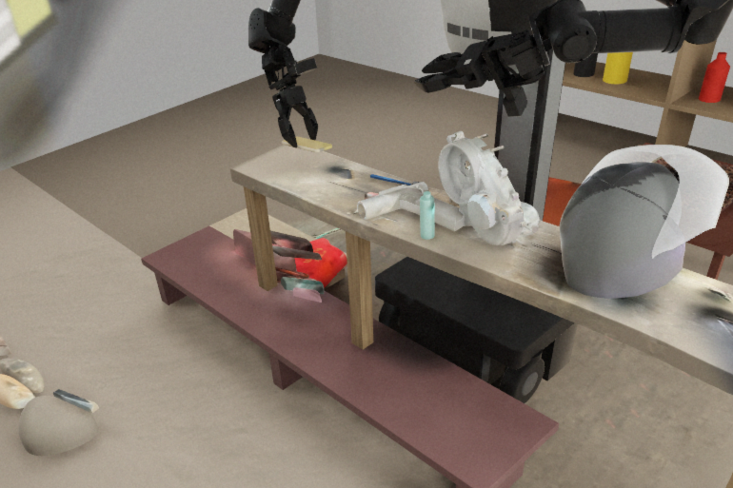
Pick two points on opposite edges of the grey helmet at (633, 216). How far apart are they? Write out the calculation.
Physical size ≈ 25.9 cm
Edges: (584, 178), (683, 256)
Size in pixels = √((683 - 584)² + (256 - 178)²) = 126 px
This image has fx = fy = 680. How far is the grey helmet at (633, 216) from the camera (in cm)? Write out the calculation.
Distance = focal length × physical size / size in pixels = 680 × 25.9 / 126 = 139.8 cm
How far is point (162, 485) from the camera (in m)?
2.045
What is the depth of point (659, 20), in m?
1.246
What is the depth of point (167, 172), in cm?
378.9
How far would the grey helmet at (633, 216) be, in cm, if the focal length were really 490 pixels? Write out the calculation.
Distance = focal length × physical size / size in pixels = 490 × 25.9 / 126 = 100.7 cm
